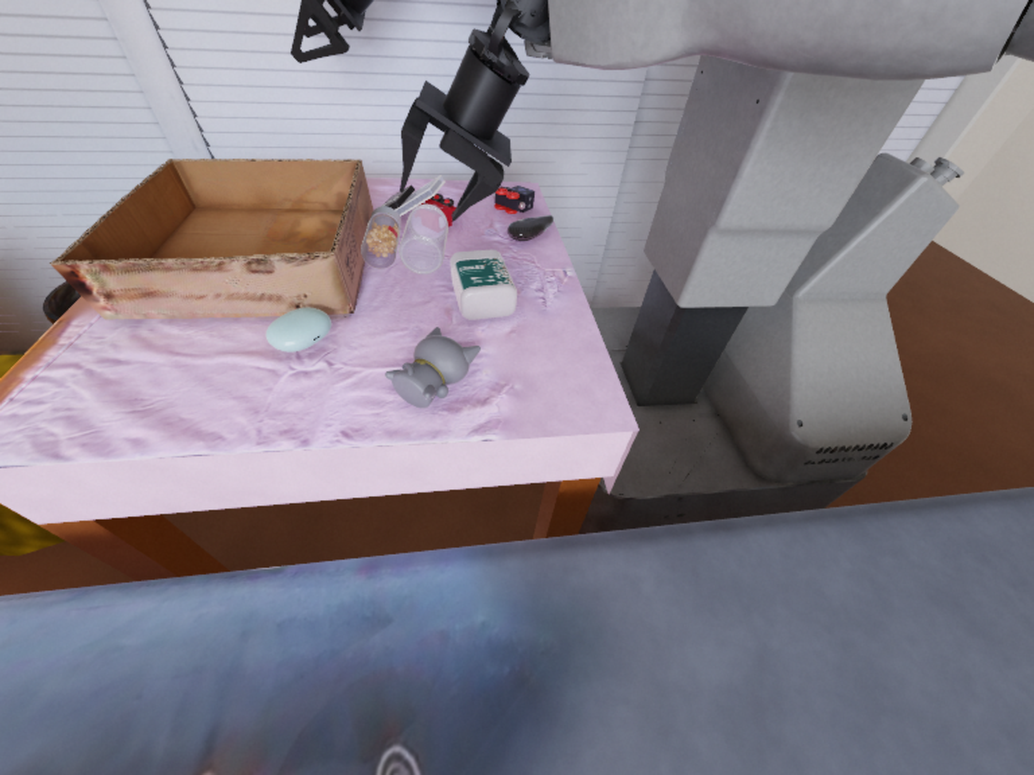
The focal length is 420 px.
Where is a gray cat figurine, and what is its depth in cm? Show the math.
Location: (416, 389)
Edges: (401, 398), (459, 344)
Size in the image = √((459 − 401)² + (398 − 344)²) = 79 px
Real size ≈ 7.1 cm
Depth = focal length × real size / size in the image = 420 × 7.1 / 79 = 37.7 cm
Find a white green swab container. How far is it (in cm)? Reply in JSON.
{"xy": [496, 289], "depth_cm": 44.1}
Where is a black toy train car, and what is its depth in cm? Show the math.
Location: (501, 198)
Edges: (494, 199), (534, 199)
Size in the image = 534 − 494 = 40 px
Real size ≈ 6.3 cm
Depth = focal length × real size / size in the image = 420 × 6.3 / 40 = 66.2 cm
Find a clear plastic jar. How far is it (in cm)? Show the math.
Location: (426, 242)
Edges: (402, 236), (445, 242)
Size in the image = √((445 − 402)² + (242 − 236)²) = 43 px
Real size ≈ 5.0 cm
Depth = focal length × real size / size in the image = 420 × 5.0 / 43 = 48.8 cm
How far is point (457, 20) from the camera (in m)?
0.716
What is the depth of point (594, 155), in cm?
90.6
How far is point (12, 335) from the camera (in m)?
1.065
